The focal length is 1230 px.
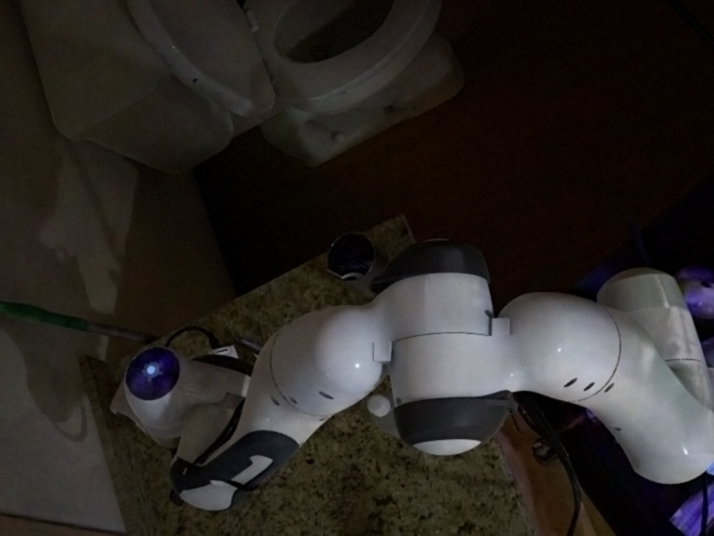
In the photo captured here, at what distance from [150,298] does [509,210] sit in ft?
2.89

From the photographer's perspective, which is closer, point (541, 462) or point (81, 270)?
point (541, 462)

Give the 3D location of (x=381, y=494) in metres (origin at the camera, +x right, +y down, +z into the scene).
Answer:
(0.037, 0.336, 1.821)

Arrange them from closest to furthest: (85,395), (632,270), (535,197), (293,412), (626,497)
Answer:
(293,412) → (632,270) → (626,497) → (85,395) → (535,197)

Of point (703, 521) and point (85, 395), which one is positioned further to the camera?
point (85, 395)

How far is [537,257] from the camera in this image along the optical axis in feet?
9.04

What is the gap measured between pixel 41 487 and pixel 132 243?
816 mm

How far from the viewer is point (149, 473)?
1971mm

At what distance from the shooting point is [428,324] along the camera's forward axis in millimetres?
1206

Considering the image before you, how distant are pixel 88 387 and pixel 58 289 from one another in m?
0.19

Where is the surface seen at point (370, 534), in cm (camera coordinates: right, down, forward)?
(2.0, 39.3, 181.0)

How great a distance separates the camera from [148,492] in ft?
6.43

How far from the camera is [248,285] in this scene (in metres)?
3.00

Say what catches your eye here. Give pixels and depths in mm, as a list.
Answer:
- toilet lid (214, 58): 2404 mm
- long pole (36, 313): 1828 mm

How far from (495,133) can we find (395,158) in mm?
249

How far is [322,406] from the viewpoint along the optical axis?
127.2 centimetres

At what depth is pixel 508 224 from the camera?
9.195 feet

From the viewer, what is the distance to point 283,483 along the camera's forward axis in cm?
188.3
